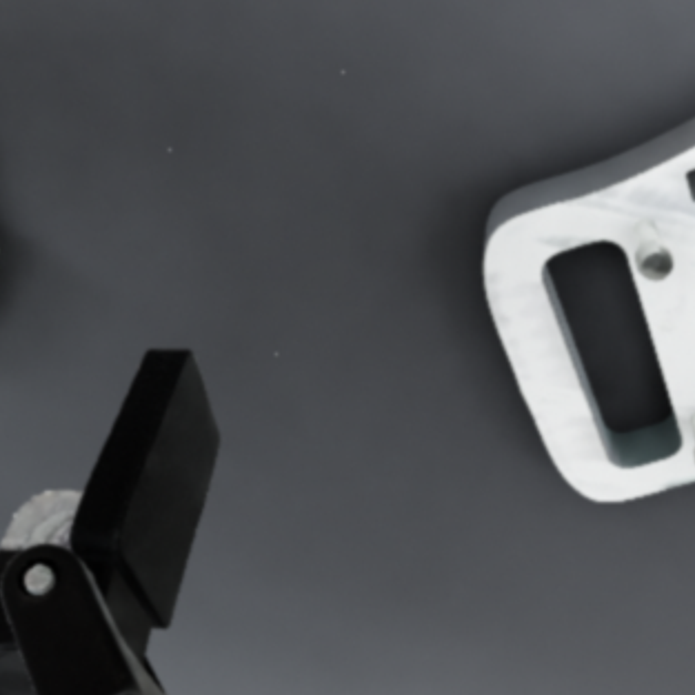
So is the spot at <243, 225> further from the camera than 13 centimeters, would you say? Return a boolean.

true

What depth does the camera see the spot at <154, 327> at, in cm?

roughly 33.1 centimeters

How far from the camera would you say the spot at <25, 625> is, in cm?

roughly 9.1 centimeters

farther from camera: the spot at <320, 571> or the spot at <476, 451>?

the spot at <320, 571>

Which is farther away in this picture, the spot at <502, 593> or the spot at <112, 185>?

the spot at <502, 593>

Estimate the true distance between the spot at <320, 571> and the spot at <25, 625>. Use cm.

roughly 31.2 centimeters

